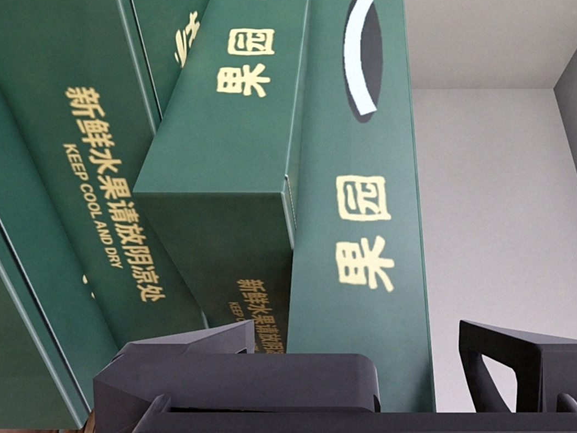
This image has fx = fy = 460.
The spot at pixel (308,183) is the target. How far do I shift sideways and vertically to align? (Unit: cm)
left 2.5 cm, up 5.7 cm
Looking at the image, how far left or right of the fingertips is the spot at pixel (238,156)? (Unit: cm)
left 5.4 cm
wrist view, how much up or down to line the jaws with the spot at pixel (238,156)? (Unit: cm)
up 7.6 cm
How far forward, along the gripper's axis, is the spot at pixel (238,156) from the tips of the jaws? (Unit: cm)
2.1 cm
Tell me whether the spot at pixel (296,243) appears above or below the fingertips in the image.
above
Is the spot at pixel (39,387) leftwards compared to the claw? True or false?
true
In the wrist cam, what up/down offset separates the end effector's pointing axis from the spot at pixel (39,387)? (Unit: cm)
down 5.4 cm
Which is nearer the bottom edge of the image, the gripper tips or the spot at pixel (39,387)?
the spot at pixel (39,387)
